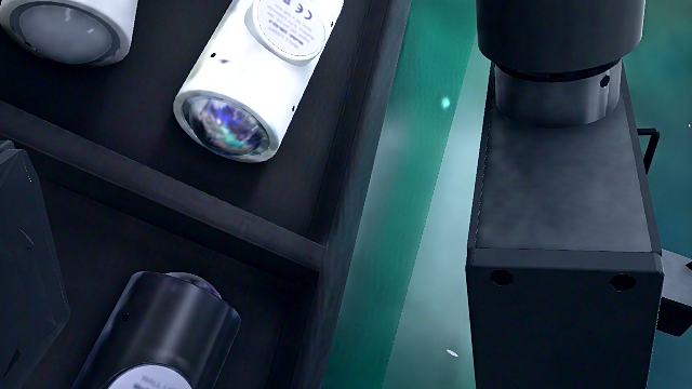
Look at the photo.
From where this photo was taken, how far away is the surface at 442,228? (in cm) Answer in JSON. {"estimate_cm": 41}
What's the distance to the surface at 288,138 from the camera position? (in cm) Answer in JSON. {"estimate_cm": 35}
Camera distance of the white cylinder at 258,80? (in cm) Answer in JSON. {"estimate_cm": 29}
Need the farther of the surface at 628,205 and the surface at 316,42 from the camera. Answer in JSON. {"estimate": "surface at 316,42"}
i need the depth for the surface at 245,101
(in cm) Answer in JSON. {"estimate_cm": 28}
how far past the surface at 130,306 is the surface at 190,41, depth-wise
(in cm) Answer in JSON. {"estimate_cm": 9}
